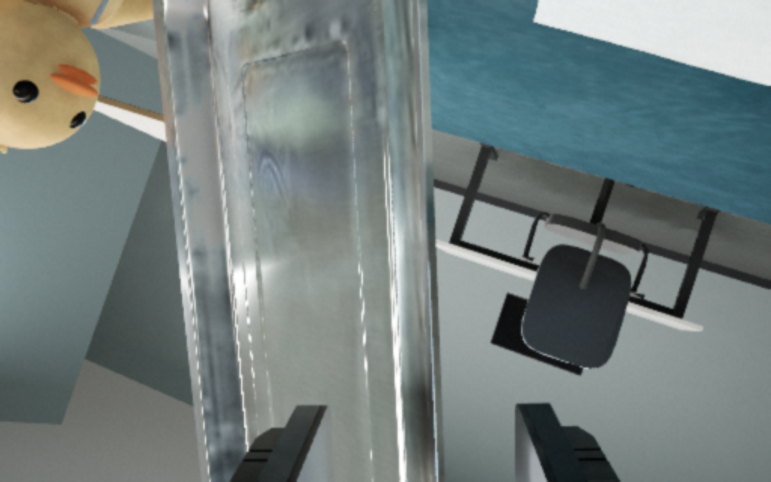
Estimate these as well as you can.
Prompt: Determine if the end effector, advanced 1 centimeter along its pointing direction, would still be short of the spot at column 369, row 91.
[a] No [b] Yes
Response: b

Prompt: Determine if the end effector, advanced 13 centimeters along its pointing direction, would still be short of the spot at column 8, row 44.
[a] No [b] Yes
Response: b

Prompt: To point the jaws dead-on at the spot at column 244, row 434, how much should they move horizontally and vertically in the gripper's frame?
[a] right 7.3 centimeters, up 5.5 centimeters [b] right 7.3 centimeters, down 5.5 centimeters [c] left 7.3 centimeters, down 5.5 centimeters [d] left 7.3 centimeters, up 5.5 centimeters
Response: c

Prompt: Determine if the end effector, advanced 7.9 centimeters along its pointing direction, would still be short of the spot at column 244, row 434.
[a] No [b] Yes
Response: b

